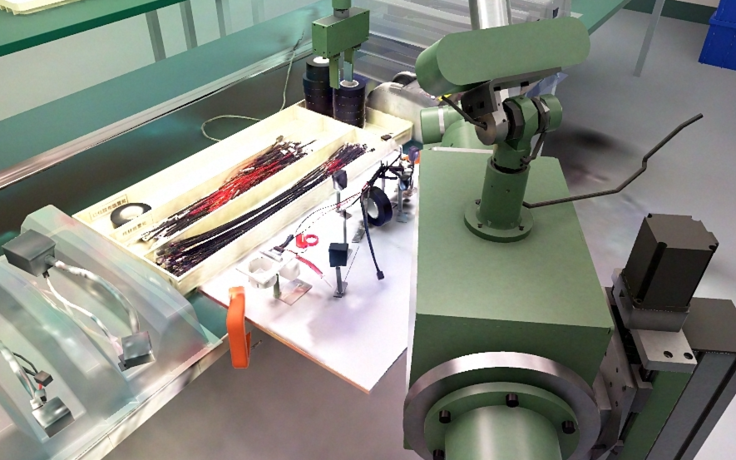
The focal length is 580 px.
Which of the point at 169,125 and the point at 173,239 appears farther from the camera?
the point at 169,125

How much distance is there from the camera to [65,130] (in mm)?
1825

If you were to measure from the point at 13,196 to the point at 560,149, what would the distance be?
100.07 inches

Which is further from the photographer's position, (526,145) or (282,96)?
(282,96)

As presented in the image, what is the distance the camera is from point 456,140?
82.1cm

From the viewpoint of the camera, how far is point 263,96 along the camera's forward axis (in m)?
1.632

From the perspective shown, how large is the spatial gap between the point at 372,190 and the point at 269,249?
0.853 feet

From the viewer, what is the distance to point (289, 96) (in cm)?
164.0

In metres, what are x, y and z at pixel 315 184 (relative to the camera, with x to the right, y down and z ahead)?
(-0.113, -0.099, 1.245)

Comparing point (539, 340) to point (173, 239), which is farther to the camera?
point (173, 239)

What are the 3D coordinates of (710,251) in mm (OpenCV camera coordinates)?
(323, 20, 546)

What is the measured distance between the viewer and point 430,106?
1.370 meters

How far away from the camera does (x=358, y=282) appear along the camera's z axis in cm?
102.6

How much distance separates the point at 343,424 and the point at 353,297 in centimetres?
86.4

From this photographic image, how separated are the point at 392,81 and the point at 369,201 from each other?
490 mm

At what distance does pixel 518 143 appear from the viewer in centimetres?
50.7

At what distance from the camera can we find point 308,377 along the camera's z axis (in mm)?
1859
